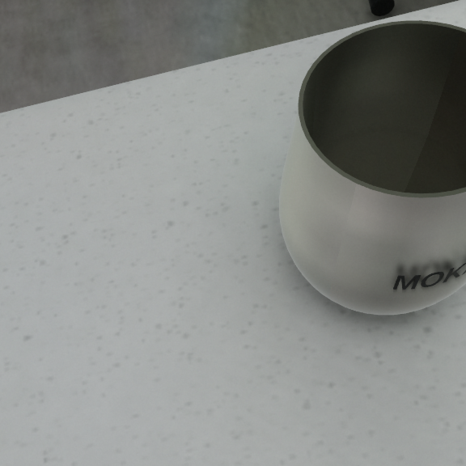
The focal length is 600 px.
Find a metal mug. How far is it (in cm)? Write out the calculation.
Location: (451, 139)
Endpoints: (349, 308), (447, 24)
Apparent size = sqrt((447 - 349)^2 + (308 - 24)^2) = 300 px
True size ≈ 11.1 cm
Depth = focal length * true size / apparent size = 600 * 11.1 / 300 = 22.2 cm
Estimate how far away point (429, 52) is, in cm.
21.8
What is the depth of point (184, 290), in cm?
29.8
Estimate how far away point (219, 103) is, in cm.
35.1
